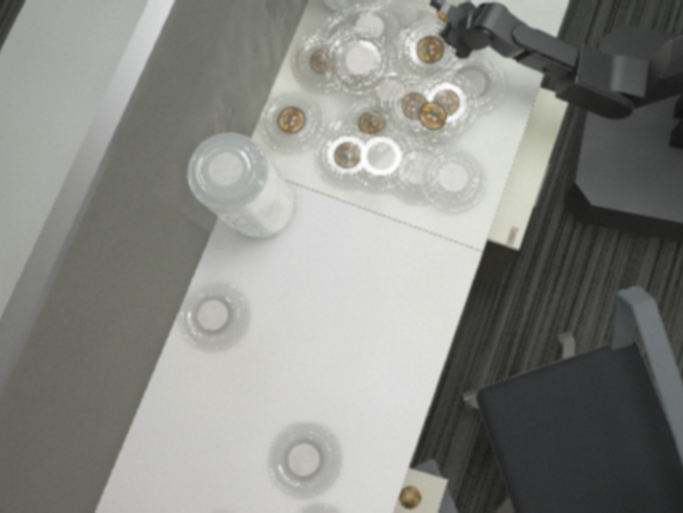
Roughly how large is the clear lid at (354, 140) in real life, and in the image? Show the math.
Actual size ≈ 13.6 cm
Endpoints: (334, 161), (377, 118)
Apparent size = √((377 - 334)² + (161 - 118)²) = 61 px
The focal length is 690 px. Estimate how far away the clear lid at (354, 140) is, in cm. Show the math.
Depth = focal length × actual size / apparent size = 690 × 13.6 / 61 = 153.8 cm
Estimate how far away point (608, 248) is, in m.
2.27
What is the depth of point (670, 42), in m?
1.34
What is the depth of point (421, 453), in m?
2.15
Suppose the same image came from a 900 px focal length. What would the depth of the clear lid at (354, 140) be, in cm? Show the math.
Depth = focal length × actual size / apparent size = 900 × 13.6 / 61 = 200.7 cm
